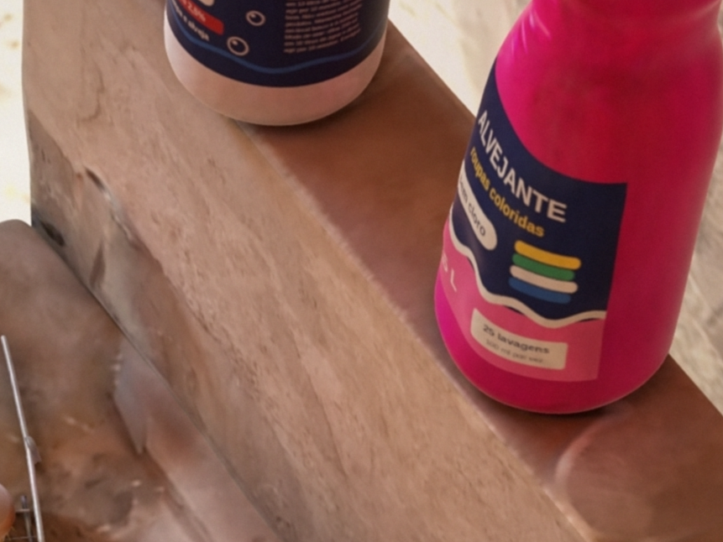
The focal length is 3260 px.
The pink bottle at column 570, row 132 has a depth from the camera of 1.29 metres.
In the depth comparison of the point at column 470, row 27 and the wire grill rack at column 30, row 450, the closer one is the wire grill rack at column 30, row 450.
The z-distance from the camera to the point at column 446, row 54 is 2.69 metres.
The point at column 216, row 400 lies at roughly 1.70 metres from the camera.
The 3D distance between the wire grill rack at column 30, row 450 and the pink bottle at column 570, row 132 comes to 0.52 metres.
The distance of the point at column 216, row 400 from the point at column 290, row 200 is about 0.23 metres.
In camera coordinates, the point at column 154, row 238 has a depth of 1.68 metres.
In this image, the depth of the point at column 329, row 148 is roughly 1.51 metres.
